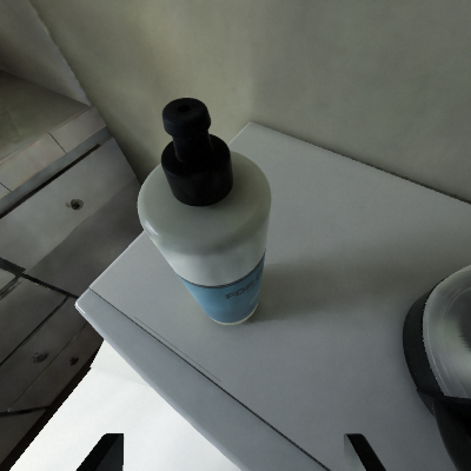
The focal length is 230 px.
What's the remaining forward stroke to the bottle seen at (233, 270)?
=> About 0.2 in.
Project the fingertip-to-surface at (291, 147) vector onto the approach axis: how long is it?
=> Close to 10.3 in.
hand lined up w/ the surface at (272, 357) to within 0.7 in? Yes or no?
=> no
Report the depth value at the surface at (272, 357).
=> Depth: 8.9 in.
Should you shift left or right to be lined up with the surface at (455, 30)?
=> Should be right.
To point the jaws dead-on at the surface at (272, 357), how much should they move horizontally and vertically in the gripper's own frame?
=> It's 1.1 in right and 1.0 in down.
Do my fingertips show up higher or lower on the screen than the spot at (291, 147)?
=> In the picture, the fingertips appear lower than the spot at (291, 147).
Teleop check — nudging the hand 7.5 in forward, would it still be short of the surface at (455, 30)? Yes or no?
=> no
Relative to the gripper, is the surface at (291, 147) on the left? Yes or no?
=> no
